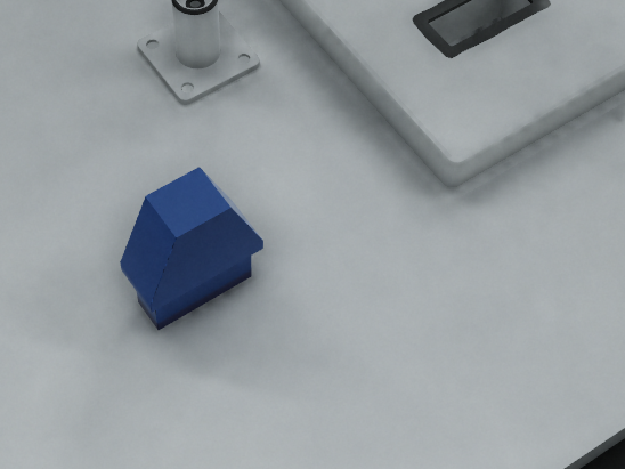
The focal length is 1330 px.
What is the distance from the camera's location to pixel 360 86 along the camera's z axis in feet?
0.799

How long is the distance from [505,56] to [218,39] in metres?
0.052

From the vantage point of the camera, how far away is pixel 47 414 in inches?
8.26

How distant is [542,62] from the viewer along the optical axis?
0.240 meters

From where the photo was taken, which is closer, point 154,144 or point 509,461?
point 509,461

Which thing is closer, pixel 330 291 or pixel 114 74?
pixel 330 291

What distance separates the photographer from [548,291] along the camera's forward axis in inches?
8.86

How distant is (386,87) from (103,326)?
2.58 inches

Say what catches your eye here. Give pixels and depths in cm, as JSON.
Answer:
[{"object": "small blue block", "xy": [199, 253], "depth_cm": 20.5}]

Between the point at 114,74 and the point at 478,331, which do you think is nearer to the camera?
the point at 478,331

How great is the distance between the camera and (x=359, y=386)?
0.214m

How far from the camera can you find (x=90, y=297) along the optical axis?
0.727ft

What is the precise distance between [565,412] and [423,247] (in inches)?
1.46

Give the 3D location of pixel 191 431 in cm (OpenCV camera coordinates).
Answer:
(-1.9, 3.1, 20.9)

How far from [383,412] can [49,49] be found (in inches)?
3.77

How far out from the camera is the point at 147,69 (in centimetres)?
24.8

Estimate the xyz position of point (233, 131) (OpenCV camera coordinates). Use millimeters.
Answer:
(-14, -19, 241)

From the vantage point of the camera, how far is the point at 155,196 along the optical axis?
0.201m
